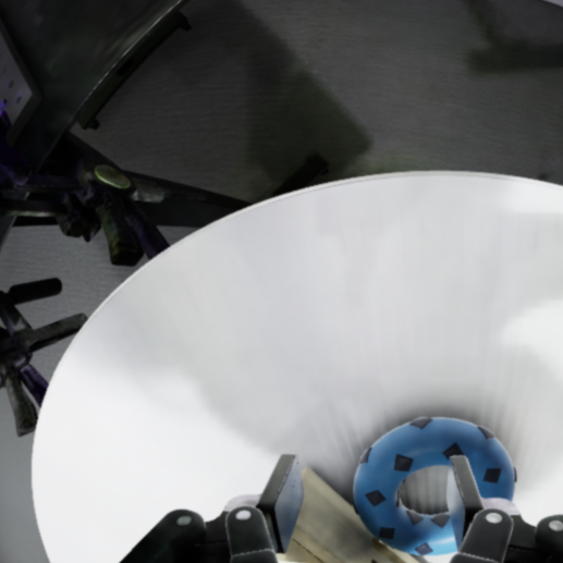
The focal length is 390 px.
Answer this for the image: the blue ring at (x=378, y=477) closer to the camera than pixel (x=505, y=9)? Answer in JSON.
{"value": true}
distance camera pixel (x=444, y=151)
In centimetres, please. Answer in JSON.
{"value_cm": 114.3}
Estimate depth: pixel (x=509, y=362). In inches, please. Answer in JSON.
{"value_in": 7.2}
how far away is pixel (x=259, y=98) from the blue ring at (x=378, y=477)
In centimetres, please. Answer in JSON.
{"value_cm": 134.6}
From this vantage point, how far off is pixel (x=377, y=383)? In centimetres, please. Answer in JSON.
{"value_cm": 20.3}
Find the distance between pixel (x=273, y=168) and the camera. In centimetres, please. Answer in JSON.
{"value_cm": 129.5}
